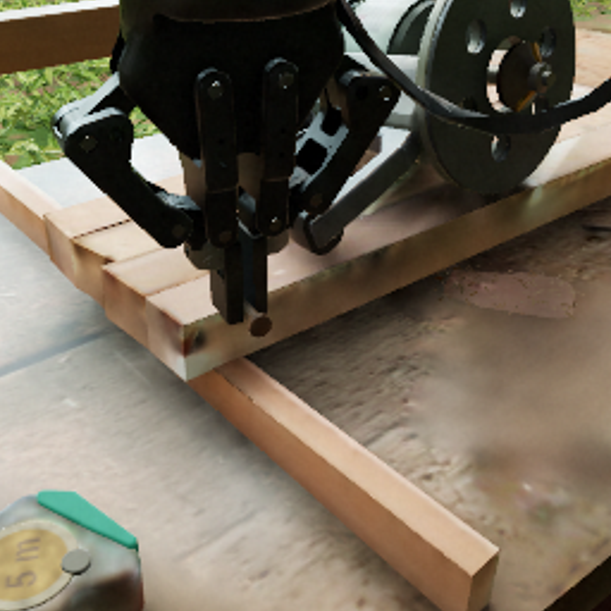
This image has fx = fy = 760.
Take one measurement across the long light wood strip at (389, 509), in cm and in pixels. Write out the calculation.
Actual size ≈ 17.3 cm
Edge pixels: (222, 362), (491, 598)
Apparent size = √((491 - 222)² + (598 - 362)²) = 358 px
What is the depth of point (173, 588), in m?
0.326
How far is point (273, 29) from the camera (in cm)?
25.9
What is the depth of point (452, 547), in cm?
30.2
